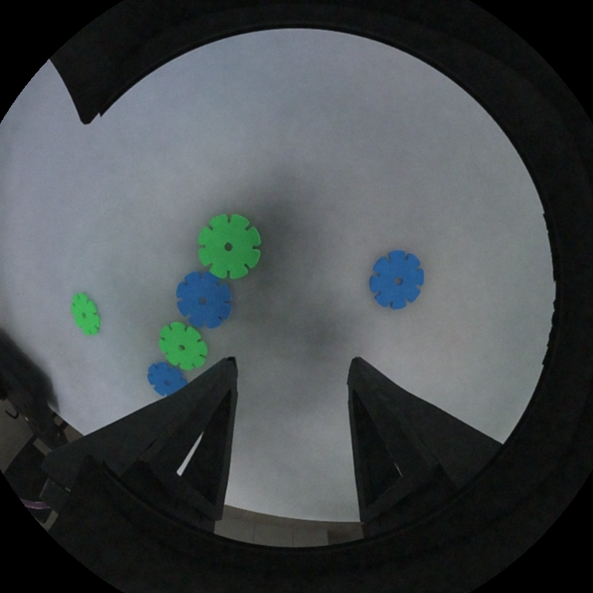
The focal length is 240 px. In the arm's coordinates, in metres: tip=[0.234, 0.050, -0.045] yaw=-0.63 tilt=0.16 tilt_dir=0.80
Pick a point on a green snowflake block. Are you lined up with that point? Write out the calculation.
Green snowflake block: at (191, 336)
Where the gripper would land: (292, 333)
Offset right in the image ~ -0.059 m
Offset up in the image ~ -0.002 m
Image right, in the arm's axes = (cos(yaw), sin(yaw)) = (cos(-0.63), sin(-0.63)) = (0.808, -0.589)
Image up, in the arm's axes = (-sin(yaw), cos(yaw)) = (0.589, 0.808)
Move = offset right * image right + offset up * image up = -0.059 * (0.808, -0.589) + (-0.002) * (0.589, 0.808) = (-0.049, 0.033) m
Target = tip + move = (0.234, 0.050) + (-0.049, 0.033) = (0.185, 0.083) m
Distance to move = sqrt((-0.049)**2 + 0.033**2) = 0.059 m
Lined up (within 0.02 m)? 0.059 >= 0.02, so no
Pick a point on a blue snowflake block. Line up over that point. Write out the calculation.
Blue snowflake block: at (404, 271)
Where the gripper would land: (292, 333)
Offset right in the image ~ 0.061 m
Offset up in the image ~ 0.036 m
Image right, in the arm's axes = (cos(yaw), sin(yaw)) = (cos(-0.63), sin(-0.63)) = (0.808, -0.589)
Image up, in the arm's axes = (-sin(yaw), cos(yaw)) = (0.589, 0.808)
Move = offset right * image right + offset up * image up = 0.061 * (0.808, -0.589) + 0.036 * (0.589, 0.808) = (0.070, -0.007) m
Target = tip + move = (0.234, 0.050) + (0.070, -0.007) = (0.304, 0.043) m
Distance to move = sqrt(0.070**2 + (-0.007)**2) = 0.070 m
Lined up before the move (within 0.02 m)? 0.070 >= 0.02, so no
